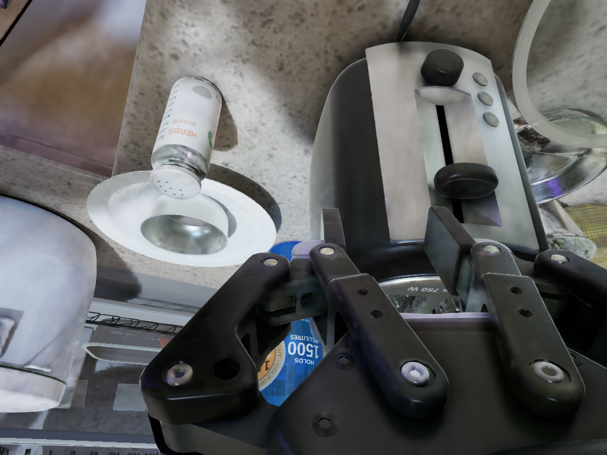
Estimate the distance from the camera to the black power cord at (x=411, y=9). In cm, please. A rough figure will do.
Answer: 28 cm
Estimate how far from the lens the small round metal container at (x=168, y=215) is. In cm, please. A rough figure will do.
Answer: 54 cm
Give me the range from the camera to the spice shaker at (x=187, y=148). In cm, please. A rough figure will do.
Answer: 30 cm
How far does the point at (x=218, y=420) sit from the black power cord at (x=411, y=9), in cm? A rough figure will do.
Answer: 30 cm
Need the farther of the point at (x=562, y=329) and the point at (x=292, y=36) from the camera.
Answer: The point at (x=292, y=36)
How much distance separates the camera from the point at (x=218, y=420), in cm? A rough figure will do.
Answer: 8 cm
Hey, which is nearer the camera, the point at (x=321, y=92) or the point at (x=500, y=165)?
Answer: The point at (x=500, y=165)
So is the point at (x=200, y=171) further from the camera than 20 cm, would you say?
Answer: Yes
